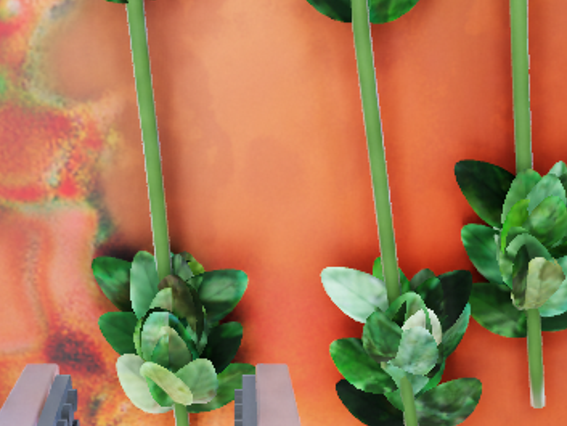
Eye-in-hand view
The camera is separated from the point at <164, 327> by 13 inches.
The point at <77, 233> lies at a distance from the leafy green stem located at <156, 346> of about 2 inches.
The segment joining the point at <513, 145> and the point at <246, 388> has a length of 9 inches.
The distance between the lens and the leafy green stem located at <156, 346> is 13 inches.
